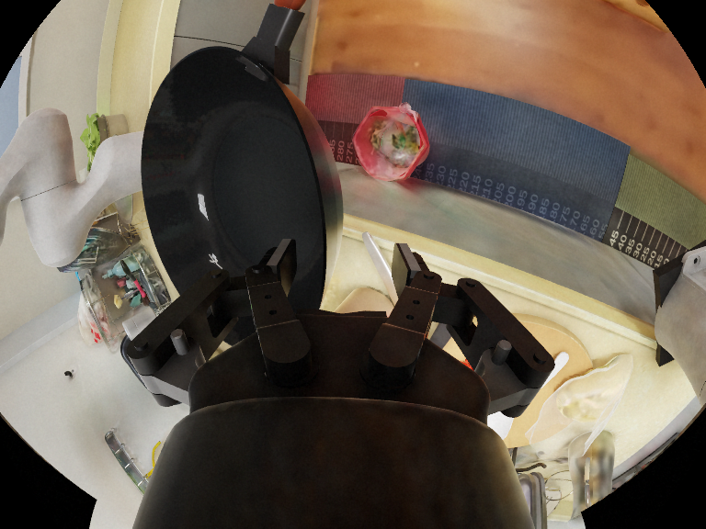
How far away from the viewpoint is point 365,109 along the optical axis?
107.9 centimetres

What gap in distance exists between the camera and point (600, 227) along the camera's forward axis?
77.8cm

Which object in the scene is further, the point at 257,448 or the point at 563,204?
the point at 563,204

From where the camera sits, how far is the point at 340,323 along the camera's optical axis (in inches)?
3.36

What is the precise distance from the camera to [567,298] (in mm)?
297

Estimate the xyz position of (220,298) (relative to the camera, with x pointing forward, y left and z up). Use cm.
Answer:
(10.5, 5.6, -1.5)

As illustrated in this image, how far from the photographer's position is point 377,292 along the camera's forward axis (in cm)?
41.5

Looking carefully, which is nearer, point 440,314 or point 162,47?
point 440,314

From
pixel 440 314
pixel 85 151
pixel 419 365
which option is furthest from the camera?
pixel 85 151

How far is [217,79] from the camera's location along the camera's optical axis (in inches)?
7.23

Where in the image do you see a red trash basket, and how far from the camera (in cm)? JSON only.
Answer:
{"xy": [387, 135], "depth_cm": 94.4}

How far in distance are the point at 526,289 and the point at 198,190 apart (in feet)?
1.459

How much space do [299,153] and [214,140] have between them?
0.423 ft

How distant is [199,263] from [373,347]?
1.039 feet

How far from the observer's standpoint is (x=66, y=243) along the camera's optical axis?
24.2cm

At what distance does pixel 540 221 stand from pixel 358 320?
0.954 meters

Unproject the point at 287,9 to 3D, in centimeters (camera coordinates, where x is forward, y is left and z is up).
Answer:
(10.4, 3.8, 14.6)

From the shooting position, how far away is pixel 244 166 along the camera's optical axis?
0.845ft
